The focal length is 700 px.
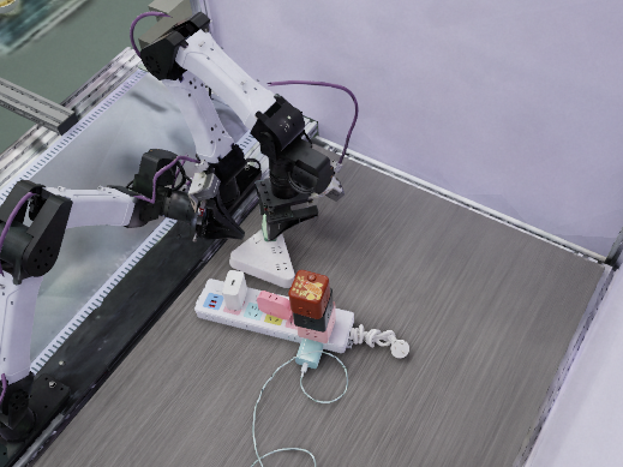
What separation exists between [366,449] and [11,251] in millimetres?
659

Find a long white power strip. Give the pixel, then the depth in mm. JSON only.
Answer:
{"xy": [210, 309], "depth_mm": 1345}

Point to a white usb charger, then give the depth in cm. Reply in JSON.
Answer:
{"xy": [234, 289], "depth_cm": 130.3}

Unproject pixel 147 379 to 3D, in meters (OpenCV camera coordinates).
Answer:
(-0.305, 0.272, 1.293)

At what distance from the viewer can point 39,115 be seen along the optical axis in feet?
5.554

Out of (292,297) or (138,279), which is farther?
(138,279)

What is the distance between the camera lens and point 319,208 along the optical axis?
152.4cm

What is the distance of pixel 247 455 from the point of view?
1198 millimetres

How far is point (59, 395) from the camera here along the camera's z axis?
1257 mm

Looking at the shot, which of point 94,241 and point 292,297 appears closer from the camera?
point 292,297

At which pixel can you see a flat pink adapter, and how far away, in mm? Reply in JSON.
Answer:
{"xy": [264, 303], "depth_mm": 1300}

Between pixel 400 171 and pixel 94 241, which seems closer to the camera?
pixel 94 241

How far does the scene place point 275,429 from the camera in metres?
1.224

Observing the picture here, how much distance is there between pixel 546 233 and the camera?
1.501m

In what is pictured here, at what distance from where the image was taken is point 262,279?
140.1 cm

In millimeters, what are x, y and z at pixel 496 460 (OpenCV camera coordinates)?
(313, 384, 1173)

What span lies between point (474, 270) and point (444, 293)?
0.084 m

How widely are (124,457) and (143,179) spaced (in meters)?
0.498

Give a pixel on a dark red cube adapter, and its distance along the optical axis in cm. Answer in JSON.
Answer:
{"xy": [313, 305], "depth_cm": 114.6}

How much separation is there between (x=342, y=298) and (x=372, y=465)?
337 mm

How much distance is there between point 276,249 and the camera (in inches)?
55.92
